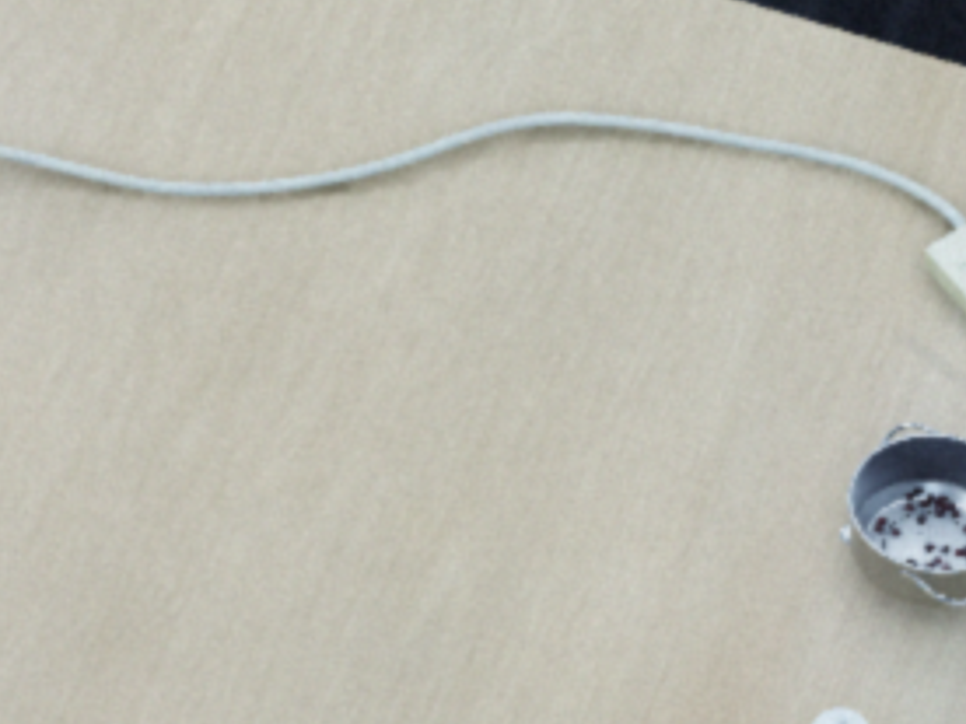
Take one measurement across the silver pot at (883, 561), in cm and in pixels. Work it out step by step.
Real size ≈ 12.6 cm
Edge pixels: (903, 600), (958, 437)
Size in pixels = √((958 − 903)² + (600 − 437)²) = 172 px
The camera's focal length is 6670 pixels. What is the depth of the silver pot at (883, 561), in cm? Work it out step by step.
Depth = focal length × real size / size in pixels = 6670 × 12.6 / 172 = 488.6 cm
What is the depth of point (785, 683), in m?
4.590
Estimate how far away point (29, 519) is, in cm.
461.9
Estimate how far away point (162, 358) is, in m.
4.701
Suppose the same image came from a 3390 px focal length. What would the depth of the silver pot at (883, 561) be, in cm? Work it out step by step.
Depth = focal length × real size / size in pixels = 3390 × 12.6 / 172 = 248.3 cm
